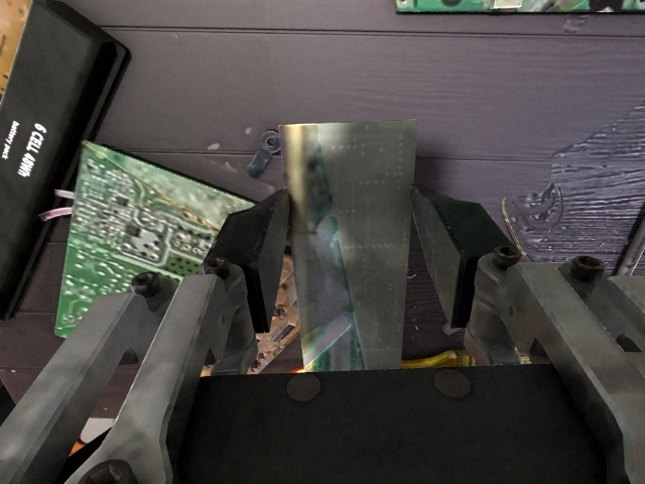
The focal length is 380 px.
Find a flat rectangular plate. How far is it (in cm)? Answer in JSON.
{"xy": [327, 168], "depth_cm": 13.1}
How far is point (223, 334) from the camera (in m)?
0.07
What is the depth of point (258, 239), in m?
0.09
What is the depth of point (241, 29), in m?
0.19
